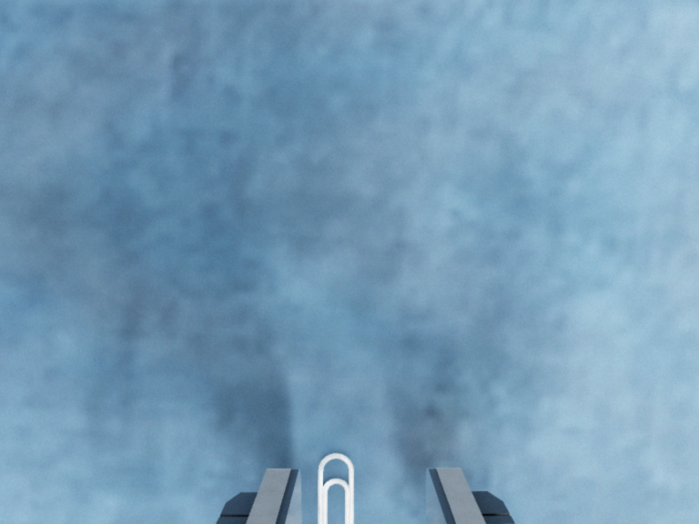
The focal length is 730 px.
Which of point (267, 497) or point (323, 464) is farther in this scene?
point (323, 464)

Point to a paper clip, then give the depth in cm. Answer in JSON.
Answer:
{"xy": [349, 512], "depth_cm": 16.7}

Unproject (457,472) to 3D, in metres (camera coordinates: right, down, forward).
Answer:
(0.021, 0.042, 0.145)

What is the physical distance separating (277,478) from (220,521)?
0.01m

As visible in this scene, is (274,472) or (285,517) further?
(274,472)

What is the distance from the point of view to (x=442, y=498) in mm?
132

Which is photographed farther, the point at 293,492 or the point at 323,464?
the point at 323,464

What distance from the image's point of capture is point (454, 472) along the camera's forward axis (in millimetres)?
145

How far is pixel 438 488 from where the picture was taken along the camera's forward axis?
0.14m

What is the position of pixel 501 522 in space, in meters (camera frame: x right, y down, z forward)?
(0.028, 0.047, 0.131)

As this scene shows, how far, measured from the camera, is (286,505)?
130mm

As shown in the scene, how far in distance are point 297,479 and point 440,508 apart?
30 mm

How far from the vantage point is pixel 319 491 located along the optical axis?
0.17 m

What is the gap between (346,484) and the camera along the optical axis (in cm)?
16.7

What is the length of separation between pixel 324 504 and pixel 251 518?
0.05 meters

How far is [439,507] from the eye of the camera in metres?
0.13

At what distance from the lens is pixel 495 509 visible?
13.7 cm
